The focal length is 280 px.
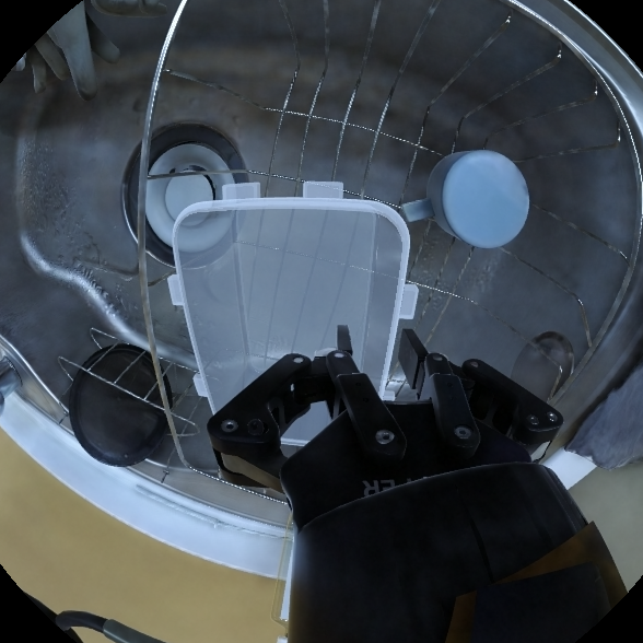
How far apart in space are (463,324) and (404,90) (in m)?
0.263

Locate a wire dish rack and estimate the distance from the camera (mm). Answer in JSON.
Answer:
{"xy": [141, 254], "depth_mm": 120}

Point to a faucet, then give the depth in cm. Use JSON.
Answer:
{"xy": [15, 382], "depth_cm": 22.5}

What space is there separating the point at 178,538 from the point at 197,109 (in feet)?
1.701

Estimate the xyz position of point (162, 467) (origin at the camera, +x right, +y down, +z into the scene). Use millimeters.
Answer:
(-189, 172, 261)

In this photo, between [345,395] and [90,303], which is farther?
[90,303]

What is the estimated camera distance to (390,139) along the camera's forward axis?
224mm

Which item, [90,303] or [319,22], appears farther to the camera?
[90,303]

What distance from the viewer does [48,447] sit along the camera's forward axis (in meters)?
0.255

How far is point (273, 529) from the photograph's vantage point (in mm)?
275

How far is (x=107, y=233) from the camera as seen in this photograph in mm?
309

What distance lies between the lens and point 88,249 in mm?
320

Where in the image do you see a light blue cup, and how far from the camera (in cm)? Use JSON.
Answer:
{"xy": [479, 210], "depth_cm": 16.2}

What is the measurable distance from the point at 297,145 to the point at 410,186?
120 mm

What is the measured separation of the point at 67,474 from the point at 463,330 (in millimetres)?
590

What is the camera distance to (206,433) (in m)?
0.293

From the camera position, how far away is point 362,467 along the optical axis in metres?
0.072

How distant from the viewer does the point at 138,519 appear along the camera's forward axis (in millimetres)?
249

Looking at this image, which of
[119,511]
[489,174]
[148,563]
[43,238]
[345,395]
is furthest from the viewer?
[43,238]

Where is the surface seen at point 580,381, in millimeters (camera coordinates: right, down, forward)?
(187, 43, 137)
